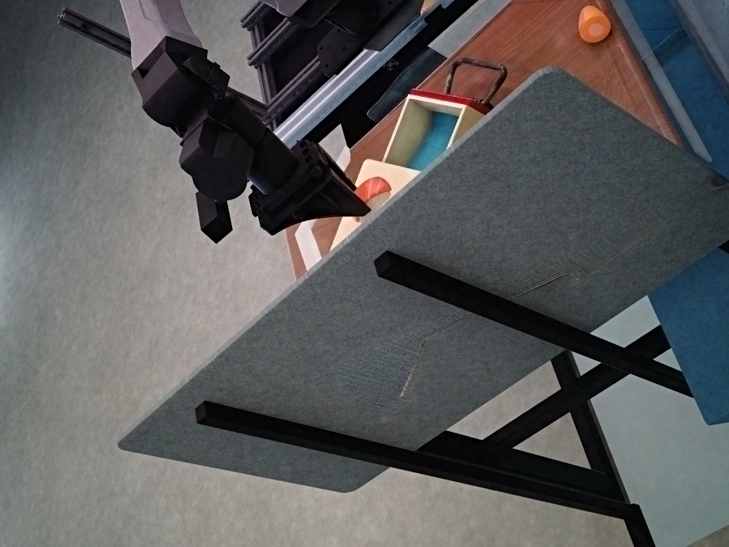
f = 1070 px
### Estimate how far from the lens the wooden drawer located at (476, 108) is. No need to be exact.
1.3 m

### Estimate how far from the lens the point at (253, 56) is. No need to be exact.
1.8 m

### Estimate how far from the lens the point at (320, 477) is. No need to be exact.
1.4 m

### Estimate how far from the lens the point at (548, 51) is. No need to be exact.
1.3 m

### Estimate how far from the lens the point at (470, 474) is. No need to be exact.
1.5 m

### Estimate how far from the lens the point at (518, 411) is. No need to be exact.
2.0 m

